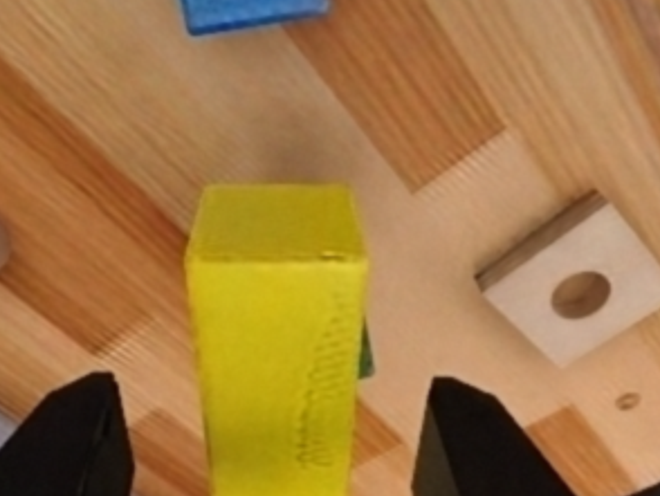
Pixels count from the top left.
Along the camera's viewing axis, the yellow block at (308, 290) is 9.0 cm out.
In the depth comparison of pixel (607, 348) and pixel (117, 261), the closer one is pixel (117, 261).
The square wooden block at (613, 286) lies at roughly 18.3 cm from the camera.
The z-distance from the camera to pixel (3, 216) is 17.1 cm.
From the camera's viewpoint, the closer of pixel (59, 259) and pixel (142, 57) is pixel (142, 57).
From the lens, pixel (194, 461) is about 22.6 cm away.
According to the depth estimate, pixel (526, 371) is 21.2 cm from the camera.
